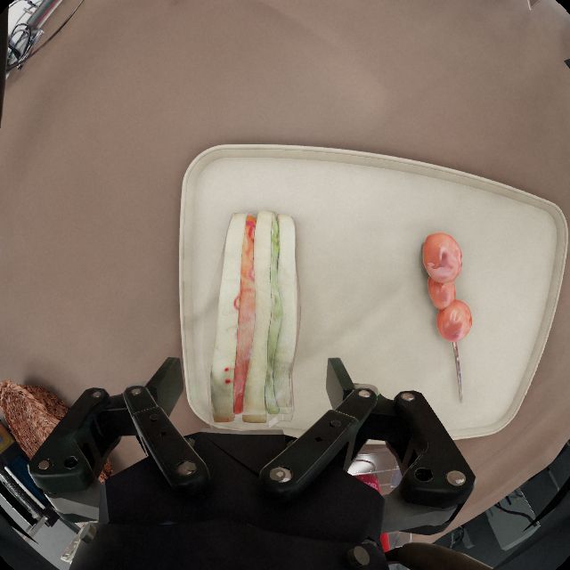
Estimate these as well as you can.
Please identify which of the spot at pixel <424, 460> and the meat skewer at <457, 316> is nearest the camera. -> The spot at pixel <424, 460>
I want to know how far the sandwich at <257, 298> is from the camera. Roughly is fine. -> ~16 cm
Distance from camera to the spot at pixel <418, 22>: does it exceed 40 cm? -> No
Please report the distance between the lens and the spot at pixel <283, 160>. Roughly is fine. -> ~20 cm
